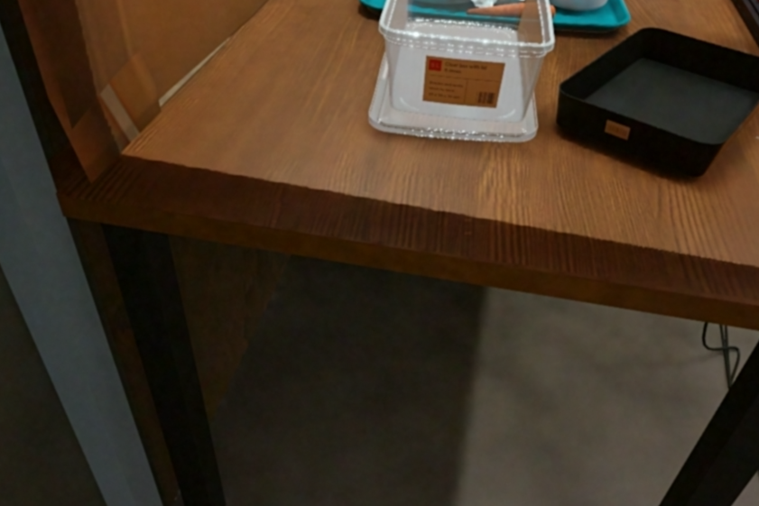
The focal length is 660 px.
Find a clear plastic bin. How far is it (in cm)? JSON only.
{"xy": [459, 48], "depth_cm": 68.9}
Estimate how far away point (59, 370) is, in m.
0.749
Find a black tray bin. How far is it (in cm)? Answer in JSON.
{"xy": [693, 96], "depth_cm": 83.0}
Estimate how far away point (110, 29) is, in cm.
66.5
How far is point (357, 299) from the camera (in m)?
1.611
